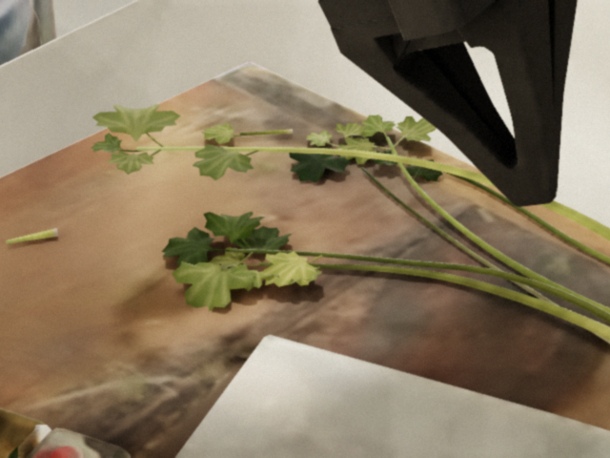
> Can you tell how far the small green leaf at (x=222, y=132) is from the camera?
72.0 centimeters
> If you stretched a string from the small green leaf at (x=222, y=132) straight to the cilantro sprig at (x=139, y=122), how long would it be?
9.8 centimeters
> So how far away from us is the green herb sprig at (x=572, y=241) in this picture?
65.2 centimeters
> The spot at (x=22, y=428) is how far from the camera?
55.6 centimeters
